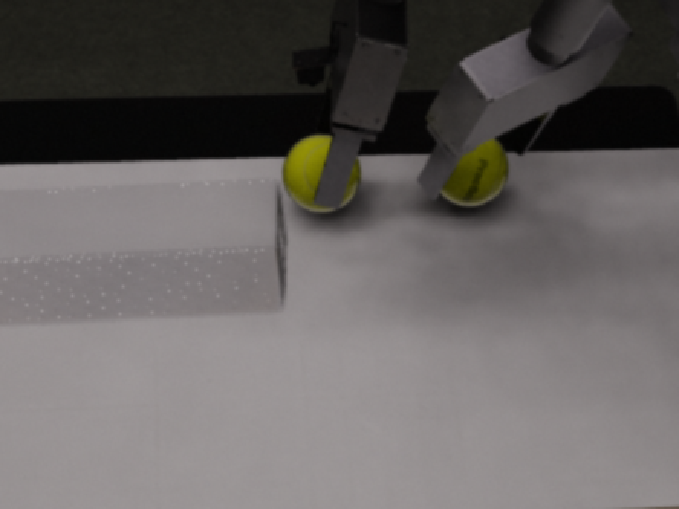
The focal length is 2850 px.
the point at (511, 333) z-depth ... 235 centimeters
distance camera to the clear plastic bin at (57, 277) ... 232 centimeters
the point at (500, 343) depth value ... 234 centimeters
